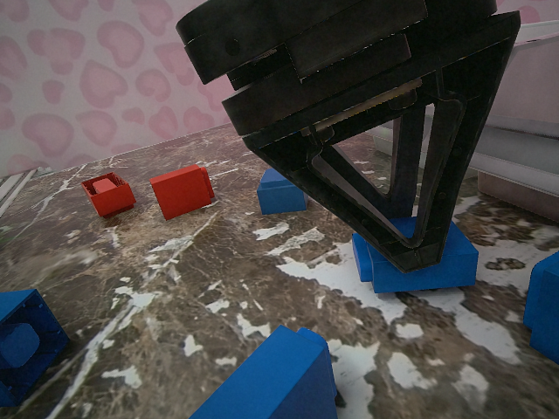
The camera depth at the surface at (167, 312) is 16.0cm.
The range offset of the red toy brick at (183, 194) beyond the surface at (279, 257) is 7.5cm.
As the crow flies, the red toy brick at (183, 194) to the surface at (39, 285) is 10.9cm.
Going straight from the surface at (105, 74) to the surface at (54, 67) covers 7.3cm.
Of the surface at (39, 285) and the surface at (525, 346), the one farther from the camera is the surface at (39, 285).
A string stretched from the surface at (126, 77) to the surface at (167, 312) would measure 55.2cm.
From the lens, the surface at (54, 67) is about 53.3cm away.
The distance between the lens and the surface at (105, 74) is 56.6cm.
